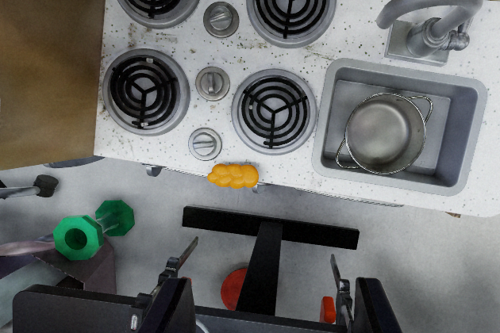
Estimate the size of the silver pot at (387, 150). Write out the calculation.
Real size ~ 13.2 cm
Edges: (377, 174), (391, 92)
Size in pixels = sqrt((391 - 377)**2 + (174 - 92)**2) = 83 px
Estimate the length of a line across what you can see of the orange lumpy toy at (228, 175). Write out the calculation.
Real size ~ 8.2 cm
Edges: (207, 175), (258, 176)
Size in pixels = sqrt((258 - 207)**2 + (176 - 175)**2) = 51 px
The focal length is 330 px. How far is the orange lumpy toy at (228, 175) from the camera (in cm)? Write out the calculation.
Distance = focal length * real size / size in pixels = 330 * 8.2 / 51 = 53.1 cm
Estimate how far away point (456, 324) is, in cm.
117.9
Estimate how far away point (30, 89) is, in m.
0.39
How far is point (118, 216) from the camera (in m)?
1.11
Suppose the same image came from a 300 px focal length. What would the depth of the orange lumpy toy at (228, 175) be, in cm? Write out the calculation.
Distance = focal length * real size / size in pixels = 300 * 8.2 / 51 = 48.2 cm
